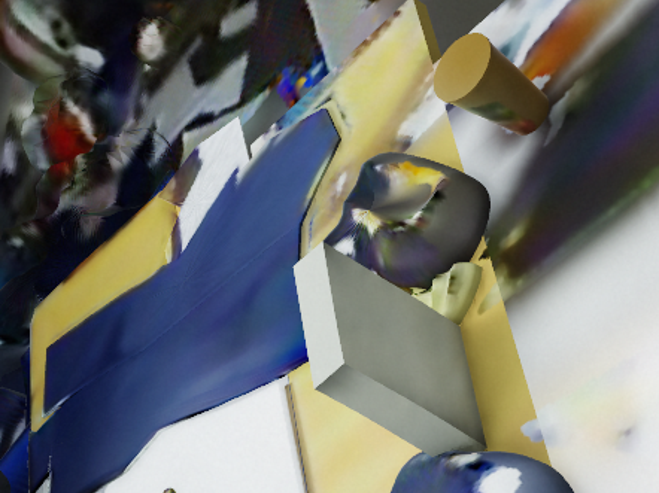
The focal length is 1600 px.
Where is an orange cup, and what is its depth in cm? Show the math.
Location: (518, 110)
Edge pixels: (446, 50), (529, 133)
Span in pixels = √((529 − 446)² + (133 − 50)²) = 117 px
True span ≈ 14.8 cm
Distance = focal length × true span / span in pixels = 1600 × 14.8 / 117 = 202.4 cm
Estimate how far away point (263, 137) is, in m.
2.467
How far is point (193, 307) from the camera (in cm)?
239.7
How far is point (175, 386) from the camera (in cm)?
234.5
